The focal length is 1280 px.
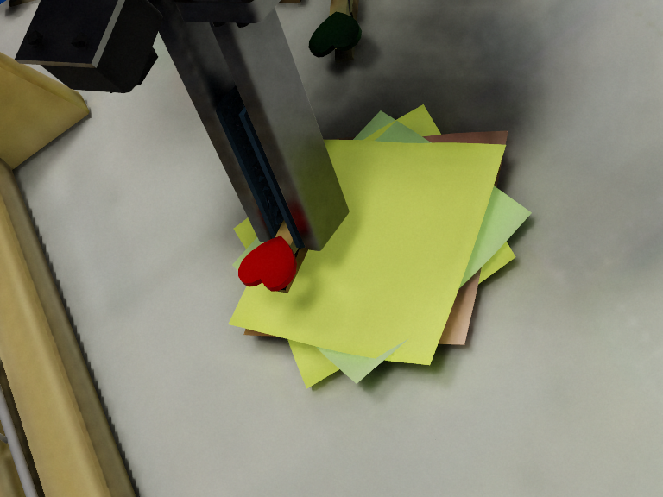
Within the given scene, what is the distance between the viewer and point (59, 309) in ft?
1.522

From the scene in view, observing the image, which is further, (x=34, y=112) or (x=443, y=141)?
(x=34, y=112)

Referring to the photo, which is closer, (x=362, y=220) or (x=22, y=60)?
(x=22, y=60)

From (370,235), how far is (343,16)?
98mm

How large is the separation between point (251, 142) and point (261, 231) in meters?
0.039

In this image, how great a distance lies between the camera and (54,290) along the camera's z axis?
474 mm

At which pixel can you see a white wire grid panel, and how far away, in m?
(28, 484), 0.402 m

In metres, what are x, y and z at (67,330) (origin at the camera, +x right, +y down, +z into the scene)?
(-0.094, 0.029, 0.457)

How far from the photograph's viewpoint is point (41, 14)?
1.060 feet

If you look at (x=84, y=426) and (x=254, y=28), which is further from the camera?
(x=84, y=426)

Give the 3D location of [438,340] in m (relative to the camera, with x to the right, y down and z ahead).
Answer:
(0.032, 0.027, 0.381)

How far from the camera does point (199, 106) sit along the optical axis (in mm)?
377

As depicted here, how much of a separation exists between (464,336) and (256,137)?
8.6 centimetres

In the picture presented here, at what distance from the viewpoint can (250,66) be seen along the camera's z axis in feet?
1.164

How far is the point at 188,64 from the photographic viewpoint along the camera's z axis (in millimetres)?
366

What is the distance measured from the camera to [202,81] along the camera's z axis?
37.0cm

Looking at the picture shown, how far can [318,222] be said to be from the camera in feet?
1.290

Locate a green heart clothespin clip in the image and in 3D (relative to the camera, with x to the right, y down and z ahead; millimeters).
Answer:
(337, 36), at (2, -77, 466)

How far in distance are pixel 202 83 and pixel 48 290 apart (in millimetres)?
134

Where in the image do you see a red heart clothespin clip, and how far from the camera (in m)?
(263, 266), 0.395 m
